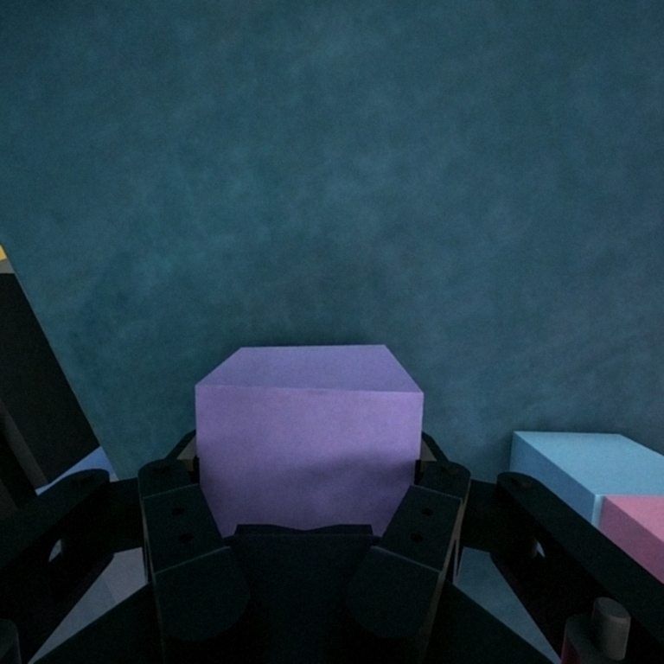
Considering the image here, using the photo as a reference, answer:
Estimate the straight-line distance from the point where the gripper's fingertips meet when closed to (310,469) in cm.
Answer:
3.7

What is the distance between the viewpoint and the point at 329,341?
0.691 feet

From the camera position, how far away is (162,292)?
0.203 m

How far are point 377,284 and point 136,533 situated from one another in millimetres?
159

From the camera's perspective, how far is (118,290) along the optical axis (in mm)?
202

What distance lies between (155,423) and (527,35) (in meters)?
0.303

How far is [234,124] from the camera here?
192 mm

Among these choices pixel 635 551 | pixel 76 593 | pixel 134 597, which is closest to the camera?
pixel 134 597

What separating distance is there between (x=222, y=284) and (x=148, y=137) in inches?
3.42

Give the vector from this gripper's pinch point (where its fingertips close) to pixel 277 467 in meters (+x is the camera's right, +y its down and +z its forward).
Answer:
(-0.008, -0.003, -0.037)

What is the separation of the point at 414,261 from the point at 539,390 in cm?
11.2

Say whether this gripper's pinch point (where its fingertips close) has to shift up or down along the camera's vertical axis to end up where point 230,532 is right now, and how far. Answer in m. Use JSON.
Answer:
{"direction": "down", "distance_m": 0.018}

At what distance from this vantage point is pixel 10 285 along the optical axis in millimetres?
248

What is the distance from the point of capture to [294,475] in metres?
0.111

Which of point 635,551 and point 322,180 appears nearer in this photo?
point 635,551

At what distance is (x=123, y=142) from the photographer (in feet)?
0.628

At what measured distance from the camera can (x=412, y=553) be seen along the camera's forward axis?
0.065 metres

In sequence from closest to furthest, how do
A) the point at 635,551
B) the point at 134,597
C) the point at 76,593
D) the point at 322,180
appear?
the point at 134,597, the point at 76,593, the point at 635,551, the point at 322,180

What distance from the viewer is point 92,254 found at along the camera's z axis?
0.653 ft

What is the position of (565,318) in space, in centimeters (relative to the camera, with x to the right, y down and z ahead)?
(14.0, -0.8, 21.4)

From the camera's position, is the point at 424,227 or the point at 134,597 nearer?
the point at 134,597

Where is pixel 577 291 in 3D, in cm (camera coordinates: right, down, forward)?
(14.7, -2.4, 21.2)

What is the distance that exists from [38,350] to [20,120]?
0.477 ft

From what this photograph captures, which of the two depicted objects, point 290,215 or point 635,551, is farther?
point 290,215

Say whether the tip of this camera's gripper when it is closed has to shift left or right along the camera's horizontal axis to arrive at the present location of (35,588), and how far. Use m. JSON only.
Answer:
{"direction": "left", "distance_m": 0.052}

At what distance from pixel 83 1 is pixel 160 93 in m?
0.056

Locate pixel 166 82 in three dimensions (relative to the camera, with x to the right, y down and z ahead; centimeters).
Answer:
(-8.8, -13.2, 18.8)
